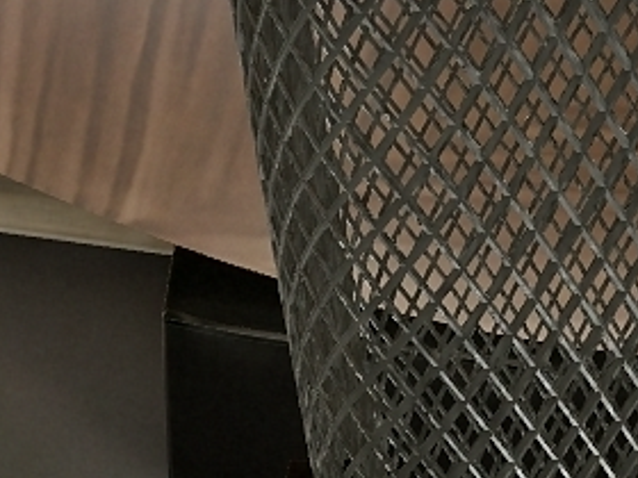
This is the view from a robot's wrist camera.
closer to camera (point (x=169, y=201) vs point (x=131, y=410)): Point (x=169, y=201).
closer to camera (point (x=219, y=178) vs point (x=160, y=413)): Point (x=219, y=178).
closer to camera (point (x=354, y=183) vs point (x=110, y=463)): Point (x=354, y=183).
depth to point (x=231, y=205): 314 millimeters.
